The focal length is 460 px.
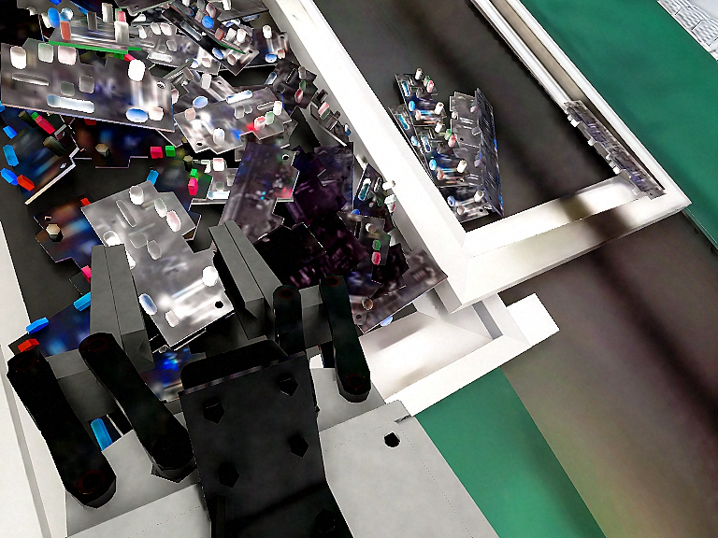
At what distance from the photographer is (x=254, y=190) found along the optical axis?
0.960 feet

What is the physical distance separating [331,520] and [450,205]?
0.351 metres

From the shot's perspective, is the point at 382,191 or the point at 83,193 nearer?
the point at 83,193

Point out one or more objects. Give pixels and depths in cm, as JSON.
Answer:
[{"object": "circuit board strip", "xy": [421, 109], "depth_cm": 46.6}, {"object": "loose board", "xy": [183, 70], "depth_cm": 30.2}]

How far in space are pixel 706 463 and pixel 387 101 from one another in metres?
0.447

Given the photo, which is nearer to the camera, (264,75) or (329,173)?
(329,173)

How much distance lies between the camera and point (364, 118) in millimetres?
399

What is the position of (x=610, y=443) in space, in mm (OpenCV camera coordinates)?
(206, 143, 373)

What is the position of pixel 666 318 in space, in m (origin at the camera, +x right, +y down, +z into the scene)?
(0.308, 0.050, 0.458)

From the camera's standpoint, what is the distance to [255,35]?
42.9cm

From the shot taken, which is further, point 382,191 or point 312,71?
point 312,71

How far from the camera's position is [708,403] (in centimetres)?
42.3

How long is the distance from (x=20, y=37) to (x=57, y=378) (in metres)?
0.334

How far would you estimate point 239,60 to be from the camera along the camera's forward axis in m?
0.398

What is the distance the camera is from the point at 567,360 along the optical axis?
1.307 feet

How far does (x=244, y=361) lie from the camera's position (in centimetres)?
10.4

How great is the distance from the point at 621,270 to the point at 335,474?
1.491 feet

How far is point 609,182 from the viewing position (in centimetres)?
52.2
